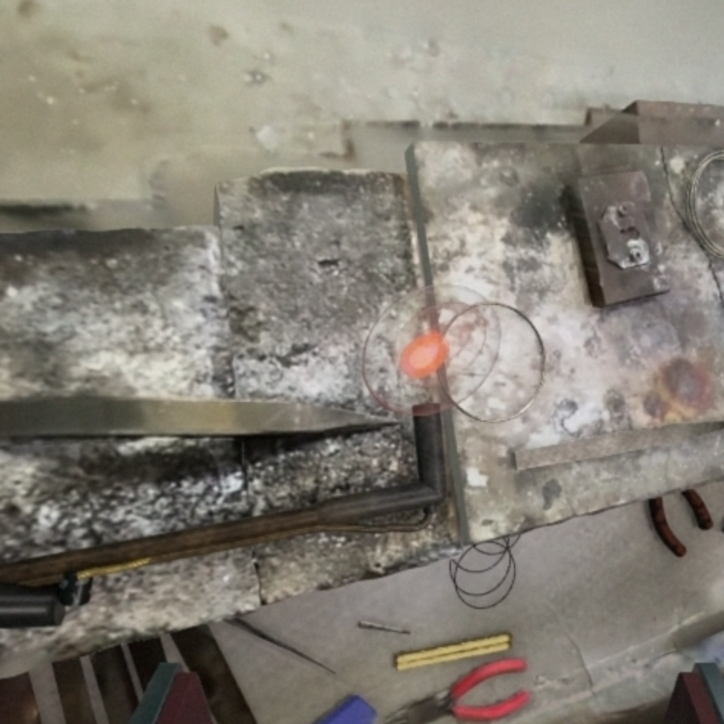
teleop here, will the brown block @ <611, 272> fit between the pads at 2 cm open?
No.
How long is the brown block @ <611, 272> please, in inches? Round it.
3 in.
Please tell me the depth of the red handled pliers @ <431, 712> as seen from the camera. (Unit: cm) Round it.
52 cm.
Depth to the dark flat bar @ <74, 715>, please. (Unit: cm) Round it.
42 cm.
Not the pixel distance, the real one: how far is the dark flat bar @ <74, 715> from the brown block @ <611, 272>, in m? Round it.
0.46 m.
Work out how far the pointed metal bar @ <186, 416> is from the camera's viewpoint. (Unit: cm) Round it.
26 cm.
